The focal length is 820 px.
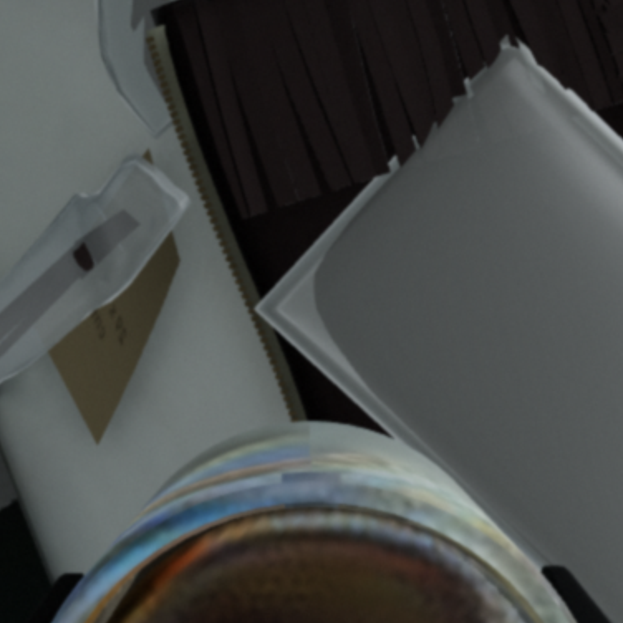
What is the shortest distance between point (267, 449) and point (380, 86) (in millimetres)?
135

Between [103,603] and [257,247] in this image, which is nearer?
[103,603]

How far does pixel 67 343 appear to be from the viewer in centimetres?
25.3

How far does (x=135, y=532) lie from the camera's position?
0.09 m

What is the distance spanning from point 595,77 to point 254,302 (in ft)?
0.36

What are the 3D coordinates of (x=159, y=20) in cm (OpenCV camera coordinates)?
(-4.2, -8.1, 22.8)

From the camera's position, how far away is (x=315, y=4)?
0.22 metres

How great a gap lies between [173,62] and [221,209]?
0.140 feet

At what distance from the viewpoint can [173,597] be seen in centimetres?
9.2

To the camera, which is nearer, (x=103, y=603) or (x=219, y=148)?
(x=103, y=603)

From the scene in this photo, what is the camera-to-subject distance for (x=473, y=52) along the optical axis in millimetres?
217

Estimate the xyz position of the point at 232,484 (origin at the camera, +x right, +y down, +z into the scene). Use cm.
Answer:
(-0.9, 1.9, 9.1)

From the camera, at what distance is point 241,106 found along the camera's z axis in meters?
0.22

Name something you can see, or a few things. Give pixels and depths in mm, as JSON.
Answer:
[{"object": "brown pleated bag", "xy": [603, 7], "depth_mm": 216}]

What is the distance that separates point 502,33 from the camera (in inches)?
8.57

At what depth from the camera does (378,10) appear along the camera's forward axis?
0.709ft
